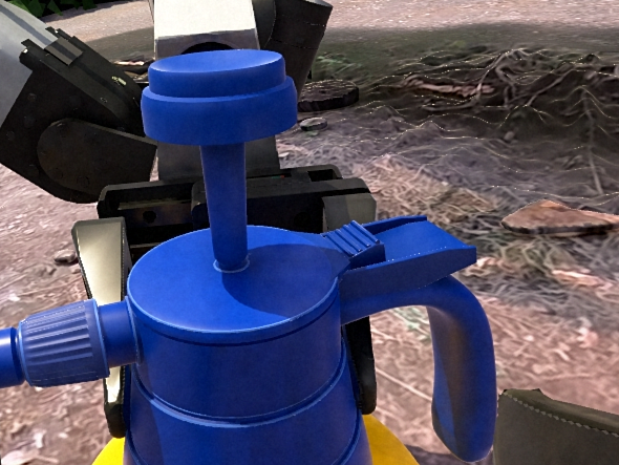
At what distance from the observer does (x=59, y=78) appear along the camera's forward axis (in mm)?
243

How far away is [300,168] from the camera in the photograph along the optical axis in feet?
0.751

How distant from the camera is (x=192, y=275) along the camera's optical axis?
138 mm

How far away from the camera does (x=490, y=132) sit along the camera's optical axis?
0.942 meters

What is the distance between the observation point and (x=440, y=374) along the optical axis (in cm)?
20.3

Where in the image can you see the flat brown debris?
[549,219]

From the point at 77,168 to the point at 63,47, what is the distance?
6.4cm

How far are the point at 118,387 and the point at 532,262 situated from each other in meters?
0.523

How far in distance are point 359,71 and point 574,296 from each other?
92.9 cm

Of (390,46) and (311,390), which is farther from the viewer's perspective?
(390,46)

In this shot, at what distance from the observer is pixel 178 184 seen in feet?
0.717

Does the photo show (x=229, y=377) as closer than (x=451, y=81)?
Yes

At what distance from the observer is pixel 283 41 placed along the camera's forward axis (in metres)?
0.256

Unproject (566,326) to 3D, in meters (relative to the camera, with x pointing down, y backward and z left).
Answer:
(0.082, -0.507, -0.217)

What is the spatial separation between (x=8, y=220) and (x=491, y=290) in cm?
67.2

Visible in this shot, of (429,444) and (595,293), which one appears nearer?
(429,444)

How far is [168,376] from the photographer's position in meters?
0.127

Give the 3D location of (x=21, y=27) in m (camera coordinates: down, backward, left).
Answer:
(-0.100, -0.253, 0.139)
